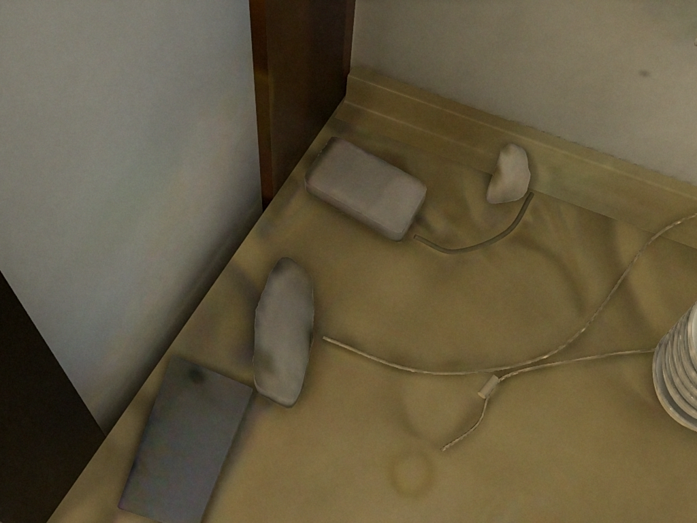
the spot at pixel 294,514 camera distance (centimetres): 86.1
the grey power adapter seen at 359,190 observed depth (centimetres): 99.4
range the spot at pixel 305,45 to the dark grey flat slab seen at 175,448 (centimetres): 40.0
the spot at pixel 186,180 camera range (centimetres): 80.8
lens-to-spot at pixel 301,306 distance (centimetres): 92.8
